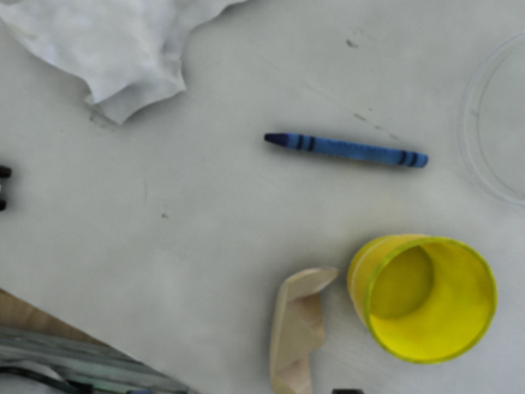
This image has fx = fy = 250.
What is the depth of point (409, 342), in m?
0.125
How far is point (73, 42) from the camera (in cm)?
9.9
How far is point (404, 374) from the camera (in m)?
0.152
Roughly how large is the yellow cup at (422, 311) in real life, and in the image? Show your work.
Real size ≈ 5.9 cm
Edge pixels: (422, 234), (422, 365)
Size in the image = 365 − 234 = 131 px
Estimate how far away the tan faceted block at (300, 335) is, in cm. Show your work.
Real size ≈ 2.8 cm
Edge pixels: (271, 330), (324, 340)
Size in the image = √((324 − 271)² + (340 − 330)²) = 54 px
Distance = focal length × real size / size in the image = 250 × 2.8 / 54 = 13.0 cm
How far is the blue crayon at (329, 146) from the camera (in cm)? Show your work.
Real size ≈ 8.5 cm
Edge pixels: (264, 136), (427, 161)
Size in the image = √((427 − 264)² + (161 − 136)²) = 165 px
Distance = focal length × real size / size in the image = 250 × 8.5 / 165 = 12.9 cm
